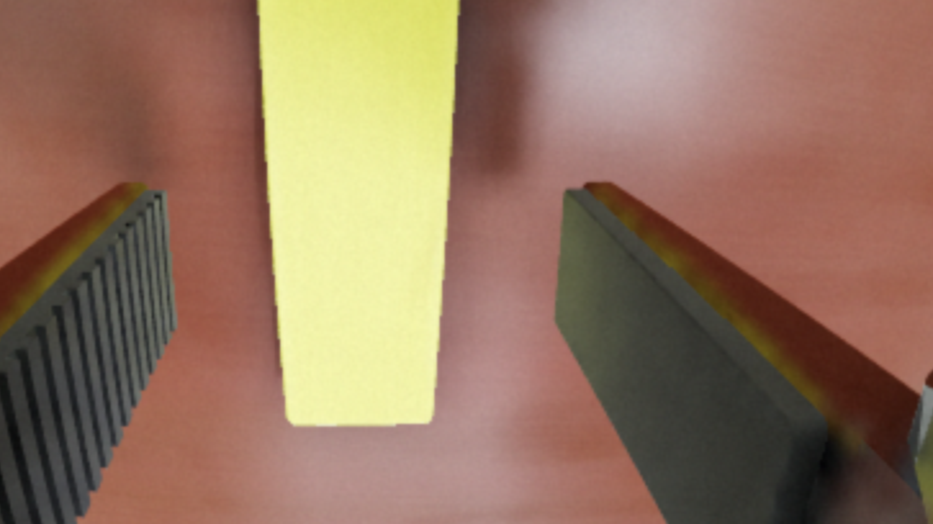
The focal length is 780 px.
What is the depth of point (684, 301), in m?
0.065
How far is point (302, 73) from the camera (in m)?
0.112
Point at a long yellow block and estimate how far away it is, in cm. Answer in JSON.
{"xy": [319, 37], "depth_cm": 11.0}
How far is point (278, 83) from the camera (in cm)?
11.3
